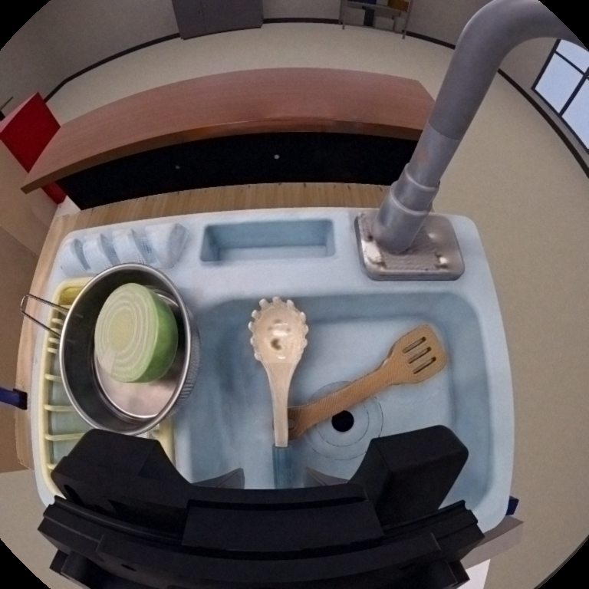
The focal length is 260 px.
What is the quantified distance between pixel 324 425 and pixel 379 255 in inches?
5.39

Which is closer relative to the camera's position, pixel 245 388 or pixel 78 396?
pixel 78 396

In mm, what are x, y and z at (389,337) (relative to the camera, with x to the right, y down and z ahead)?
(81, 36, 213)

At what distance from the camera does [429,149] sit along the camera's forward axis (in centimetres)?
9.5

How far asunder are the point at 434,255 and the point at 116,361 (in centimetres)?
20.7

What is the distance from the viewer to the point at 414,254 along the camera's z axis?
0.17m

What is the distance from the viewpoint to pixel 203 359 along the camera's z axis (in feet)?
0.56

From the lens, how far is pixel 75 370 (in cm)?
12.3

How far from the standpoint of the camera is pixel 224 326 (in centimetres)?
19.5

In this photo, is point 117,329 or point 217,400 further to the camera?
point 217,400

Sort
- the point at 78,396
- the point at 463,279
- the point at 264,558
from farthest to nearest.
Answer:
the point at 463,279 → the point at 78,396 → the point at 264,558

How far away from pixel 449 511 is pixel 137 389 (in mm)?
167

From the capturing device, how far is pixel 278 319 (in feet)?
0.60

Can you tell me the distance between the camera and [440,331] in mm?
213

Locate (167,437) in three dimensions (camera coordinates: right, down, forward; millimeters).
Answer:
(-76, 85, 128)

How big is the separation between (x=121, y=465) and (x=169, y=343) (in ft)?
0.28

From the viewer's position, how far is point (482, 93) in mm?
60
